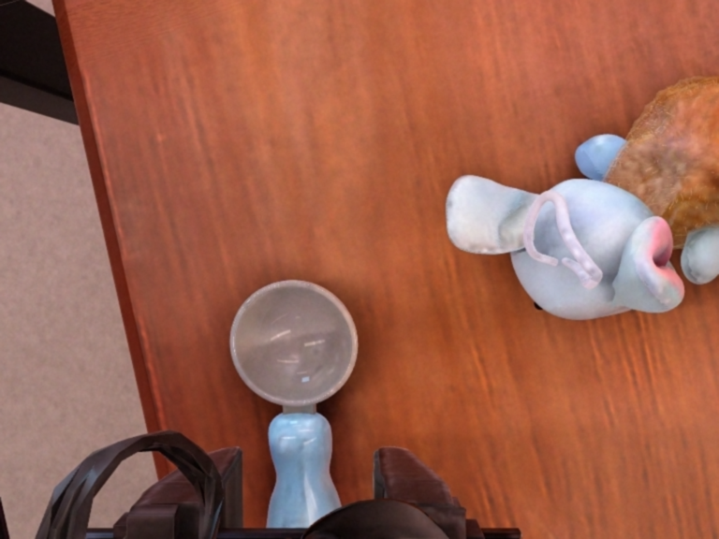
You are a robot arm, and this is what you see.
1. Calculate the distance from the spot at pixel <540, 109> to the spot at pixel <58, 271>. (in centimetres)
Around 82.2 centimetres, point to point.
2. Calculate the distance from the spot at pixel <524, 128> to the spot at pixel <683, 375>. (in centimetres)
Around 8.4 centimetres, point to point.
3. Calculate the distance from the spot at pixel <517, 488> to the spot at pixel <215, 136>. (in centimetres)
Around 14.0 centimetres, point to point.
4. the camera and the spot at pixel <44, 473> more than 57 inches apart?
No
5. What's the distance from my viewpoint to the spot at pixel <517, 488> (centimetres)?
It's roughly 20.9 centimetres from the lens.
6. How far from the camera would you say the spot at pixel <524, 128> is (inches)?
Roughly 8.0 inches.
